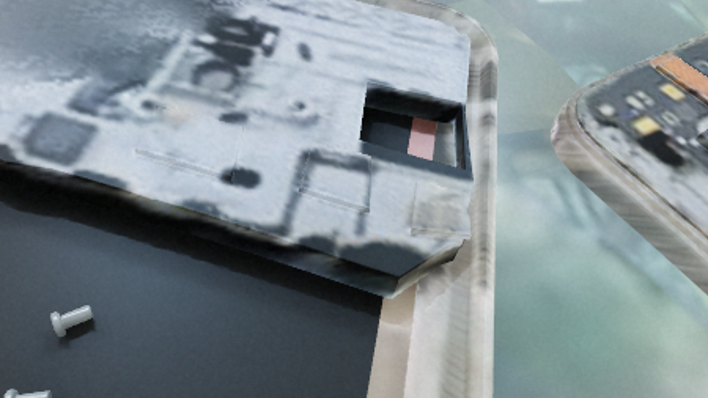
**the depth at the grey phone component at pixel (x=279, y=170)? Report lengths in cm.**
approximately 6.5 cm

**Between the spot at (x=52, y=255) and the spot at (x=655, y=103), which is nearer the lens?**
the spot at (x=52, y=255)

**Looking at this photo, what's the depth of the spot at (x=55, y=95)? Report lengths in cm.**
approximately 6.7 cm

